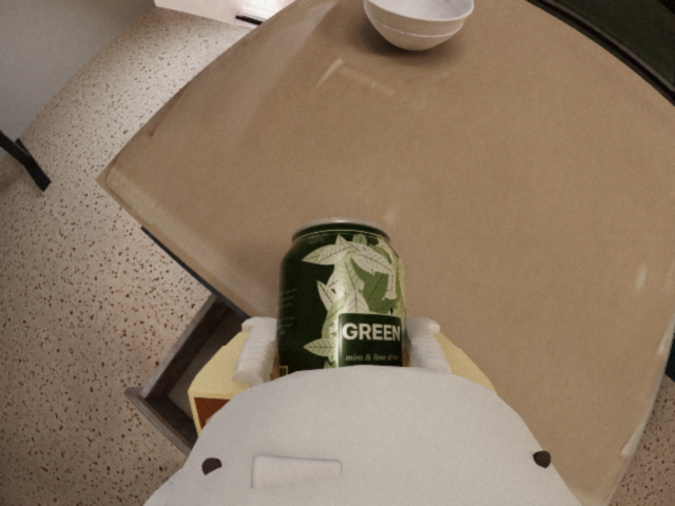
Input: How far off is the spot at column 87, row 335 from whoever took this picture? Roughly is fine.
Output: 107cm.
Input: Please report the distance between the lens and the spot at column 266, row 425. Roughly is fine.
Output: 5cm.
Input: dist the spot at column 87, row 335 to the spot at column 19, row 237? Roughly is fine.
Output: 76cm.
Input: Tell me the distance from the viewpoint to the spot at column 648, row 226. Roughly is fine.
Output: 26cm.
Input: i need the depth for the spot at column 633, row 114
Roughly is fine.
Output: 32cm.
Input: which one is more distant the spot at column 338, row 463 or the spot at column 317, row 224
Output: The spot at column 317, row 224.
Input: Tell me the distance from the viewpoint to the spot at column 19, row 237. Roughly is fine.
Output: 121cm.
